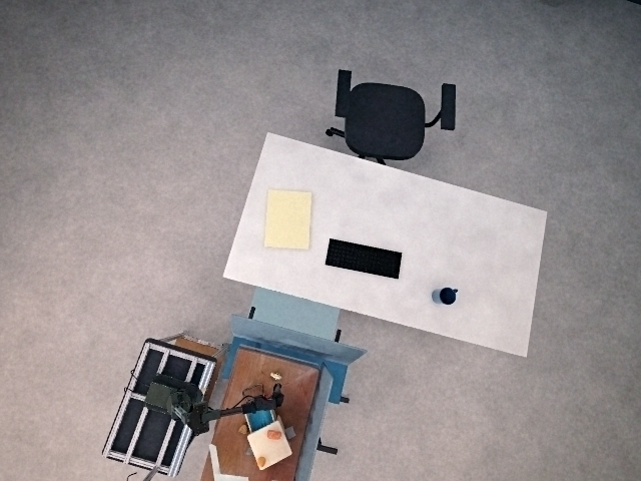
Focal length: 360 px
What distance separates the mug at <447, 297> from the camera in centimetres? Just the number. 173
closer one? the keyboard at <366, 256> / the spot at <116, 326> keyboard at <366, 256>
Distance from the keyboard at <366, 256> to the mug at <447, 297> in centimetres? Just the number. 44
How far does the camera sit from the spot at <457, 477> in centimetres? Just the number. 228
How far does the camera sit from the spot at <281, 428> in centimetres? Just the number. 153
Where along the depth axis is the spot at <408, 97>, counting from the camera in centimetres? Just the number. 217
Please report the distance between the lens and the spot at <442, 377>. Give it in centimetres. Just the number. 238
